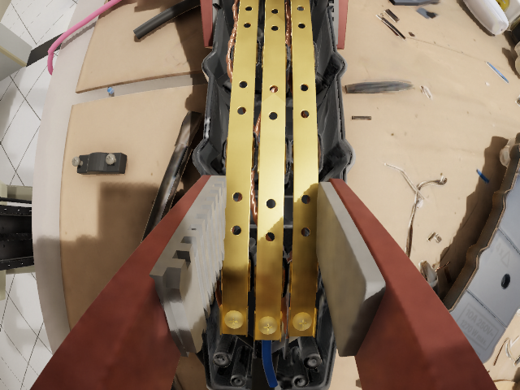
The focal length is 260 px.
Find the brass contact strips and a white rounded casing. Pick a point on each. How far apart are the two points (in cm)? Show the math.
Brass contact strips: at (300, 322), depth ≈ 6.3 cm
White rounded casing: at (483, 13), depth ≈ 10.6 cm
Difference in the image plane ≈ 23.5 cm
Depth difference = 10.6 - 6.3 = 4.3 cm
Straight-line distance = sqrt(difference in the image plane^2 + depth difference^2) = sqrt(23.5^2 + 4.3^2) = 23.9 cm
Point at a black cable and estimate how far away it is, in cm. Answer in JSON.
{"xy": [171, 10], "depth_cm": 11.5}
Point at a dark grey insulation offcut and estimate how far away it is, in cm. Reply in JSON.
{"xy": [366, 89], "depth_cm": 11.2}
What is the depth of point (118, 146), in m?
0.115
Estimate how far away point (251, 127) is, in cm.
7.1
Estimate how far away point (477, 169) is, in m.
0.109
